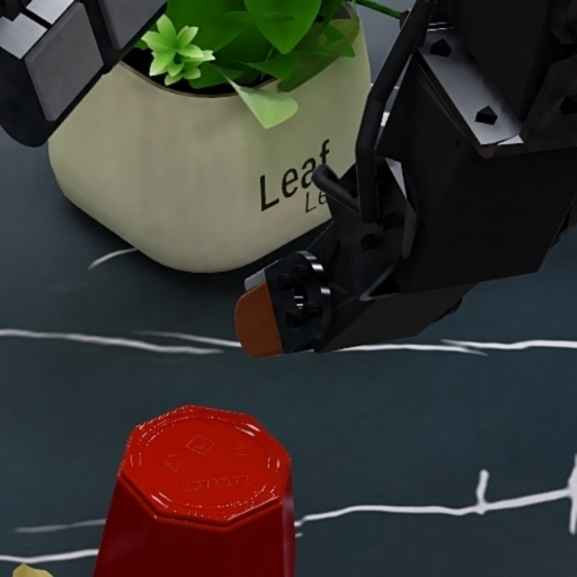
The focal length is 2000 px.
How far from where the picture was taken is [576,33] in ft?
1.128

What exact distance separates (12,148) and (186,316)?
0.121 meters

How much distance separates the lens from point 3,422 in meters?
0.672

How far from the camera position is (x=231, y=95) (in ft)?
2.293

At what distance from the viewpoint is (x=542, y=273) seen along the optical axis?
766mm

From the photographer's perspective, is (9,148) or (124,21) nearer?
(124,21)

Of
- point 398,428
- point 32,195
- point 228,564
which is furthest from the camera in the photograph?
point 32,195

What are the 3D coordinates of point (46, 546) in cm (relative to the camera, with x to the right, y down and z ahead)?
(-7.6, 8.1, 63.0)

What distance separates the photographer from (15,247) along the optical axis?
2.449ft

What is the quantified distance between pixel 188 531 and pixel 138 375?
0.536ft

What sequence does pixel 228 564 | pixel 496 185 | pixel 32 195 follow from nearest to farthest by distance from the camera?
pixel 496 185
pixel 228 564
pixel 32 195

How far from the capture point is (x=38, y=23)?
52.2cm

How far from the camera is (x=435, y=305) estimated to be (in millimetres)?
438

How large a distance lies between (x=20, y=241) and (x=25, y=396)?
86mm

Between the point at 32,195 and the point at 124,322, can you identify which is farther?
the point at 32,195

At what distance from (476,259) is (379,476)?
0.275m

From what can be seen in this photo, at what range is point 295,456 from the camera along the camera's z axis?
67.3 centimetres

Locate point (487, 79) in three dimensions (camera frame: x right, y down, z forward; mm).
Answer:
(38, -40, 382)

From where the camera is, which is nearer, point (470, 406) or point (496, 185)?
point (496, 185)

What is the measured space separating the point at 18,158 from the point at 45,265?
0.226 feet

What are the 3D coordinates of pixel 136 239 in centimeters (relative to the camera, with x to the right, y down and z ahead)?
(-5.6, -1.8, 73.5)

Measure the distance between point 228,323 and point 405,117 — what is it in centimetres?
33.9

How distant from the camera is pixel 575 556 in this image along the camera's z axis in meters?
0.649
